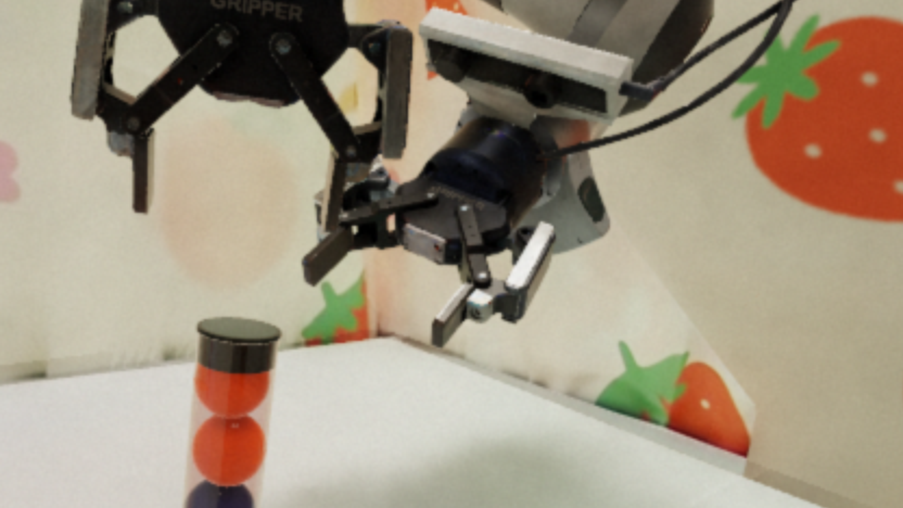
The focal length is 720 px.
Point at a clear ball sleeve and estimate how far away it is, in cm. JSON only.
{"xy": [213, 478], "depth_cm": 39.4}
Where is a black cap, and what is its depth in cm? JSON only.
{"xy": [220, 333], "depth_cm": 38.3}
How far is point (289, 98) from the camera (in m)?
0.33
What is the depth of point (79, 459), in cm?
51.2
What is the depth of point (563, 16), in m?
0.47
